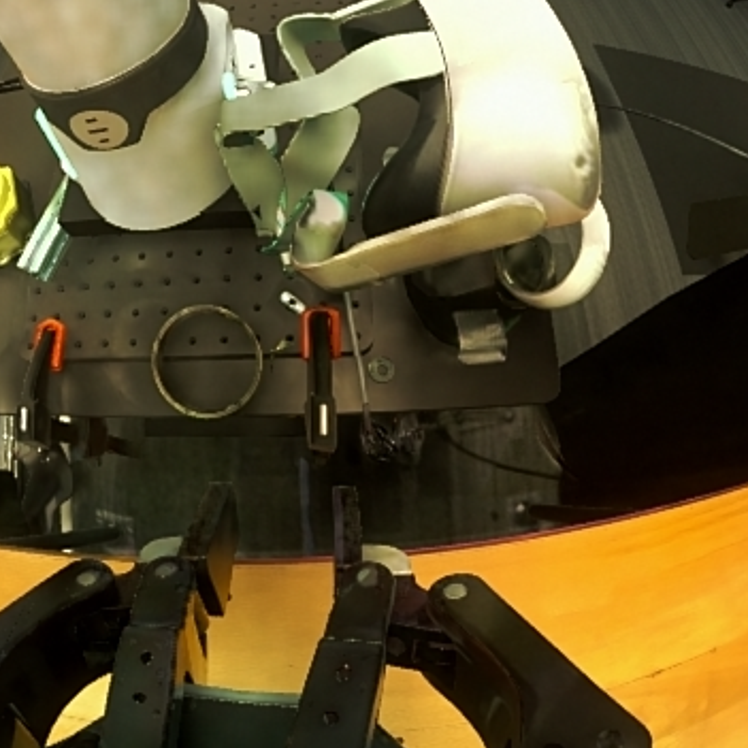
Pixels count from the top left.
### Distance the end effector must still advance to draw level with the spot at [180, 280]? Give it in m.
approx. 0.264 m

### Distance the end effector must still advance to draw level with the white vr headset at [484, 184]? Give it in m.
approx. 0.097 m

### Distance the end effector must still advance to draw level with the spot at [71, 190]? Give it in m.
approx. 0.255 m

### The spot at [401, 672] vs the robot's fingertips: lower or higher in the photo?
lower

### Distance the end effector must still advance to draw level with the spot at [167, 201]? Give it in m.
approx. 0.220 m

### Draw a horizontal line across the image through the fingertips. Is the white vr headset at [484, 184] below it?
no

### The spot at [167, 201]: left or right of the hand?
left

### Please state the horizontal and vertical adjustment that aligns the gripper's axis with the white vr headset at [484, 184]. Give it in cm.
8.2 cm to the right and 10.0 cm up

